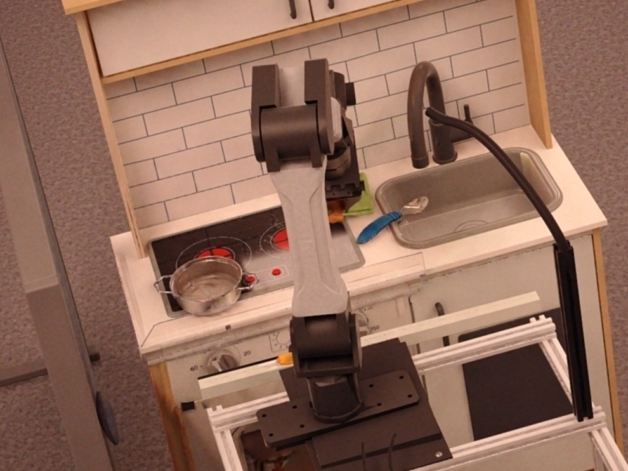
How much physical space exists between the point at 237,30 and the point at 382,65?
0.841 feet

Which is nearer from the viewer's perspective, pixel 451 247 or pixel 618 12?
pixel 451 247

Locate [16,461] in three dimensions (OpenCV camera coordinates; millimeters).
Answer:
(-512, 390, 3887)

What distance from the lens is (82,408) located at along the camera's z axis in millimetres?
2869

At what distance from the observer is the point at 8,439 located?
12.930ft

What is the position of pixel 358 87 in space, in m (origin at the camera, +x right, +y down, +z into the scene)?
(0.064, -0.210, 3.209)

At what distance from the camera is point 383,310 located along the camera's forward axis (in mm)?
3090

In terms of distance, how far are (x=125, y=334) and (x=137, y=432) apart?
0.289 m

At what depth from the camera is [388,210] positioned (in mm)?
3179

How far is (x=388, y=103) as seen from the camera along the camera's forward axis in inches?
127.35

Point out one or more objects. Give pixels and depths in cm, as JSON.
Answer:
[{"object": "tap spout", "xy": [418, 77], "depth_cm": 310.5}, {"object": "blue handled spoon", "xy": [387, 218], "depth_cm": 314.3}, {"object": "pan", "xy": [214, 275], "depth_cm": 311.5}]

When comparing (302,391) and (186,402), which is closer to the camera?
(302,391)

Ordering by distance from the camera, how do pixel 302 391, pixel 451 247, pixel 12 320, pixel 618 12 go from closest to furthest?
pixel 302 391, pixel 451 247, pixel 12 320, pixel 618 12

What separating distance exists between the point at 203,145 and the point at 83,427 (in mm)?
507

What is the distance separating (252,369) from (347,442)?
22.1 centimetres

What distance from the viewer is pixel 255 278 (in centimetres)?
309.9

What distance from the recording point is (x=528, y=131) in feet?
10.810

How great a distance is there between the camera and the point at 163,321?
3060 millimetres
